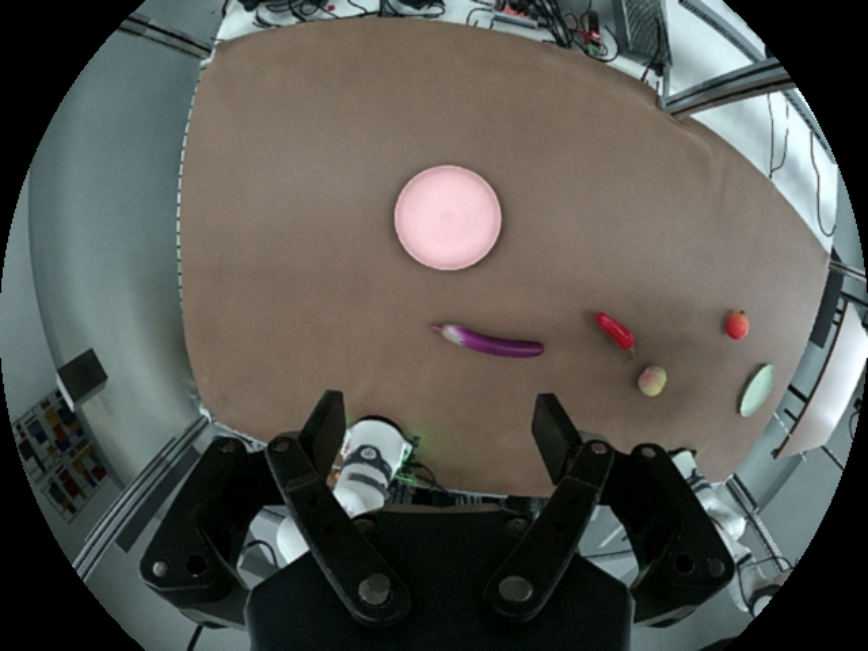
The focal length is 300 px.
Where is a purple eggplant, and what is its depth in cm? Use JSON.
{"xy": [452, 334], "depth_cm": 60.6}
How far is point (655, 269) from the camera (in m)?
0.556
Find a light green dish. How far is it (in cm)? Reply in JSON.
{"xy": [760, 391], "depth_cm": 65.3}
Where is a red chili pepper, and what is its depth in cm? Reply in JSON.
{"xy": [620, 331], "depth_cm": 57.8}
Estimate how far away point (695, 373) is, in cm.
64.6
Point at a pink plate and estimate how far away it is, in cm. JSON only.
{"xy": [426, 210], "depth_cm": 55.0}
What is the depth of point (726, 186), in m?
0.450
